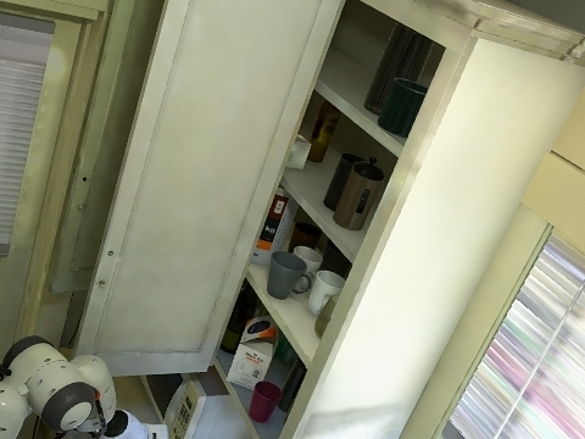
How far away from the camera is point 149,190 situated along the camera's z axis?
5.427 ft

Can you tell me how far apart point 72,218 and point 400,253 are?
97.4 centimetres

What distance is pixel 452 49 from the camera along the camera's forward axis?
132.9 cm

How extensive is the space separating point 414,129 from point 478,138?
13.3 centimetres

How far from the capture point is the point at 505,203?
5.136ft

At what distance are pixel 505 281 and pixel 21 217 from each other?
146.0 centimetres

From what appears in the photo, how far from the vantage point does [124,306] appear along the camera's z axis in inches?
70.55

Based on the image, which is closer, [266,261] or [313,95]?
[266,261]

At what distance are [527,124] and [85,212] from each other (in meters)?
1.198

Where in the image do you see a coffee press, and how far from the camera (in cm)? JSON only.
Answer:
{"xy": [349, 205], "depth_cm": 164.8}

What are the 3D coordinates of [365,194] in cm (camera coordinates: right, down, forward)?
(15.7, -5.4, 160.6)

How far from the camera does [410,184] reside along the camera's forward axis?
1.418m

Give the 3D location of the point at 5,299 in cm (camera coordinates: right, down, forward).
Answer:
(-94.4, 26.3, 237.4)

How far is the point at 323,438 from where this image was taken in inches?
67.57

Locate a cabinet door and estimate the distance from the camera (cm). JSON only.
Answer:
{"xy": [257, 82], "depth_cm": 164.2}

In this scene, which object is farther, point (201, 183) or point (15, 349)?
point (201, 183)

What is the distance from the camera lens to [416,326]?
1.650 meters

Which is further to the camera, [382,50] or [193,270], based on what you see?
[382,50]

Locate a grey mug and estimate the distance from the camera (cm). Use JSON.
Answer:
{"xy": [282, 278], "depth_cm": 182.9}

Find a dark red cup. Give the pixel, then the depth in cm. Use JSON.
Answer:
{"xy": [263, 406], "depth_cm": 185.7}

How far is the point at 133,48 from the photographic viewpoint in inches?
73.36

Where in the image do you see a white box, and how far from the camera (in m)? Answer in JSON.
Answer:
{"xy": [251, 349], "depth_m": 1.950}
